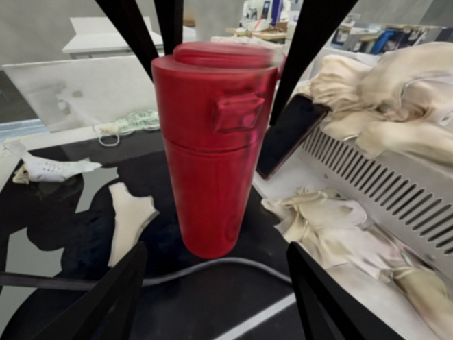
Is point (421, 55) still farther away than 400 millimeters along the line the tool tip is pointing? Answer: No
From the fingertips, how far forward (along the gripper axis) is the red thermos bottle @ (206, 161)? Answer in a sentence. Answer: The along-axis distance from the fingertips to the red thermos bottle @ (206, 161) works out to 17 millimeters.
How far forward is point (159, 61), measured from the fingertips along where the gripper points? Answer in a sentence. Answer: Projected onto the approach axis, the distance from the fingertips to point (159, 61) comes to 38 millimeters.
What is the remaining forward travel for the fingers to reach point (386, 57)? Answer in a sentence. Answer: Along the gripper's pointing direction, point (386, 57) lies ahead of the fingertips by 211 millimeters.
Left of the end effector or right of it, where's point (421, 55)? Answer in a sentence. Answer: With the gripper as reference, point (421, 55) sits to the right.
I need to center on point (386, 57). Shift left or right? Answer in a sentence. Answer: For alignment with point (386, 57), the direction of travel is right.
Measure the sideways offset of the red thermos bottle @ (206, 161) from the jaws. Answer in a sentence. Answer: Measured left/right from the fingertips, the red thermos bottle @ (206, 161) sits 6 millimeters to the left.
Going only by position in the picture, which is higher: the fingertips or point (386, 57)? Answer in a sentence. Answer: Point (386, 57) is higher in the picture.
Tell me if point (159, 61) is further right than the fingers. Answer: No
